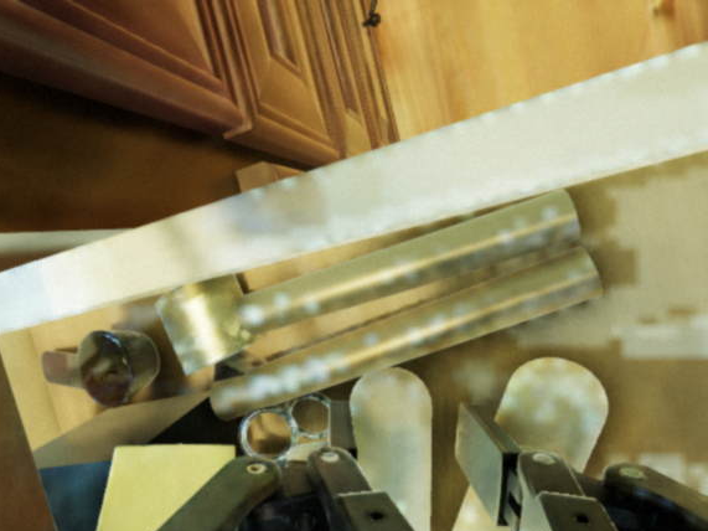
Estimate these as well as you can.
**Would a ruler show the dark round container as wider than 8 cm? Answer yes or no.**
No.

